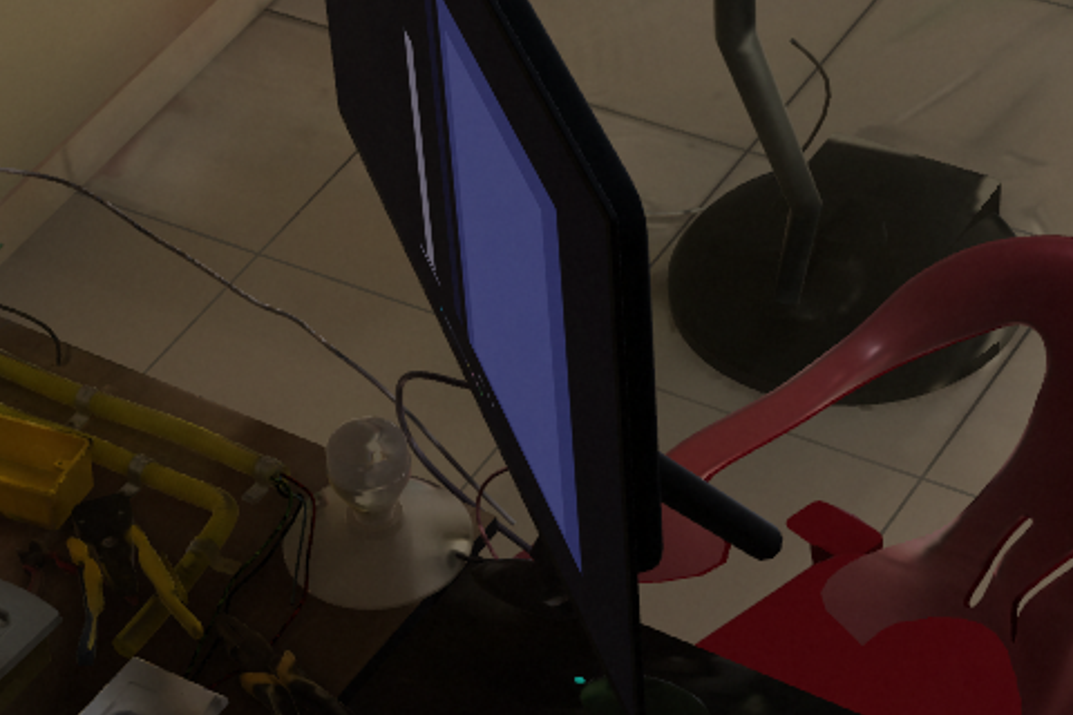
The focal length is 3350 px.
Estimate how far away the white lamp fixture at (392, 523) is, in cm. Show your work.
True size ≈ 13.3 cm
Edge pixels: (387, 607), (399, 427)
Size in the image = √((399 − 387)² + (607 − 427)²) = 180 px
Depth = focal length × true size / size in the image = 3350 × 13.3 / 180 = 247.5 cm
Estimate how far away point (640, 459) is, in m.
2.05
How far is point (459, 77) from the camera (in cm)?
214.5
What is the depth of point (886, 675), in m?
2.87
